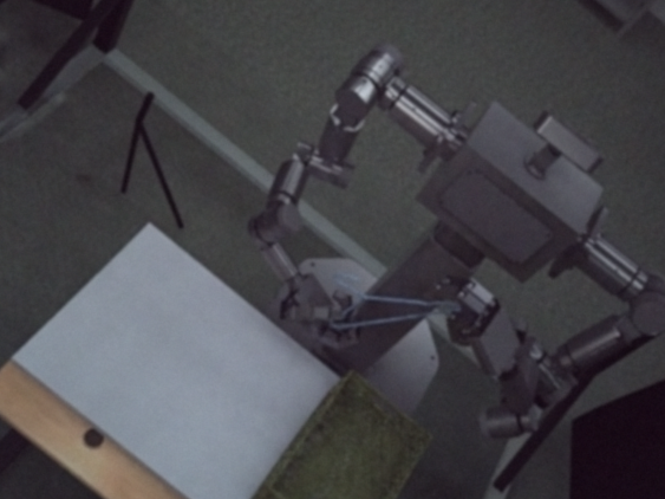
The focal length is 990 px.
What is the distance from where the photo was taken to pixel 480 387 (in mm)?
3498

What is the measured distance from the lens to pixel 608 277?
2160 mm

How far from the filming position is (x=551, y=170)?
2.120m

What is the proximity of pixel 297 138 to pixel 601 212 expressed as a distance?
5.740 ft

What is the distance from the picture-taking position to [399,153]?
3914 millimetres

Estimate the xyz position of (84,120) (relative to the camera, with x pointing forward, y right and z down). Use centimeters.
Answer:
(335.2, -83.0, -43.4)

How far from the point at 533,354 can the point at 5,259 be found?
1629mm

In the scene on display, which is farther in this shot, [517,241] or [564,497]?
[564,497]

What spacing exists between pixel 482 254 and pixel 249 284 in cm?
120.7

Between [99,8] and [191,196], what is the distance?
0.676 m

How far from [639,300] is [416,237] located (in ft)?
5.397

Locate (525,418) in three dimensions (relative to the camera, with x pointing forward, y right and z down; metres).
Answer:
(1.999, 0.392, 0.342)

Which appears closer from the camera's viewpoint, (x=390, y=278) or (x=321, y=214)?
(x=390, y=278)

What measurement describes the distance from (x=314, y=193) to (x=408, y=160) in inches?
19.32

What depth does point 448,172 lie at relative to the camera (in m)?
2.130

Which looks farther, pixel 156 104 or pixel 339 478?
pixel 156 104

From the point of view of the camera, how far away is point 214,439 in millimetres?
2288

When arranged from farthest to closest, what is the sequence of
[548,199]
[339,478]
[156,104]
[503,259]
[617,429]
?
[156,104] > [617,429] > [339,478] > [503,259] > [548,199]

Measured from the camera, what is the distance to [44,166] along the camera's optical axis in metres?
3.198

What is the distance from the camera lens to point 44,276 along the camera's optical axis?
3008 millimetres

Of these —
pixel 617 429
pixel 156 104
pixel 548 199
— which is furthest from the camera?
pixel 156 104

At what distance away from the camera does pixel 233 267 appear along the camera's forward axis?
130.26 inches

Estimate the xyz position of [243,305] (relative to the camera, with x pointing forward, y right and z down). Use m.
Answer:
(2.499, -0.222, 0.141)
